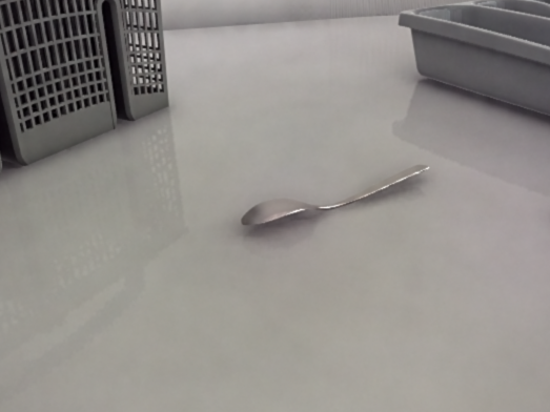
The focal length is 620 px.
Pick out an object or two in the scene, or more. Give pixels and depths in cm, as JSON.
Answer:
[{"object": "grey cutlery basket", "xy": [37, 52], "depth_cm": 39.9}, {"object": "silver teaspoon", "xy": [276, 206], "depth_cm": 31.8}]

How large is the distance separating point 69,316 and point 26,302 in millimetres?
25

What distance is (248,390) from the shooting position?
22.3 cm

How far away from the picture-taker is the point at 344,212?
341mm

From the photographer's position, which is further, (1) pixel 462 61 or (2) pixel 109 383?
(1) pixel 462 61

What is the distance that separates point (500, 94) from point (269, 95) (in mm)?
193

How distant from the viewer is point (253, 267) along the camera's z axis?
0.295 meters

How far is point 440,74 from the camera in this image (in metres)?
0.547

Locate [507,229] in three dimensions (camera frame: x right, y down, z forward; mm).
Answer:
(121, 12, 319)

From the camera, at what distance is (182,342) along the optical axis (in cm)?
24.8

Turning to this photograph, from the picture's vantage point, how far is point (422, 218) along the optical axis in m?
0.333

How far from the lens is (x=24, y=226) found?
13.32 inches

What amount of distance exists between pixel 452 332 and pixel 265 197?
0.488 ft

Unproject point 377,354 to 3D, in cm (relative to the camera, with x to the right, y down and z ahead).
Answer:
(3.9, 5.7, 23.7)

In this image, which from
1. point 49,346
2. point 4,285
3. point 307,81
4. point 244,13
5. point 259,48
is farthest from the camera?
point 244,13

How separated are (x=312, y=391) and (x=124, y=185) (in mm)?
207

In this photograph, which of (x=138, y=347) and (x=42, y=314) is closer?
(x=138, y=347)

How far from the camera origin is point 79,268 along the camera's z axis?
0.299 metres
